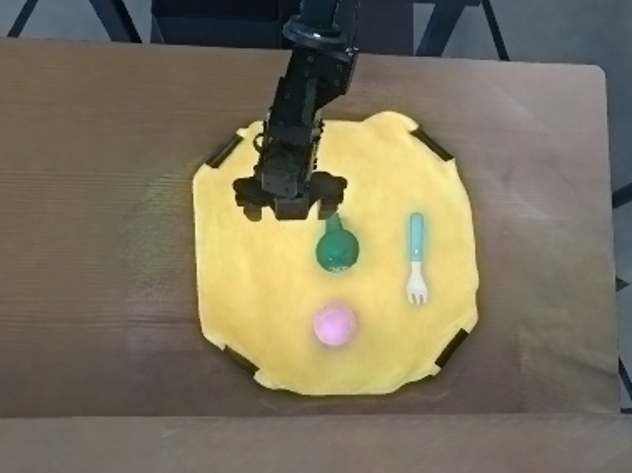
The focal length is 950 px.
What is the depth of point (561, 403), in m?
1.018
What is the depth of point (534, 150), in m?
1.074
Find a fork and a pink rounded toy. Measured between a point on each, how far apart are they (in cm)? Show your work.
Fork: pixel (417, 285), depth ≈ 100.7 cm
Pink rounded toy: pixel (336, 328), depth ≈ 95.5 cm
Gap in the image plane ≈ 8.8 cm
Depth gap = 100.7 - 95.5 = 5.2 cm
Straight-line distance = sqrt(gap in the image plane^2 + depth gap^2) = sqrt(8.8^2 + 5.2^2) = 10.2 cm
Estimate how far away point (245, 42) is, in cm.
139.1
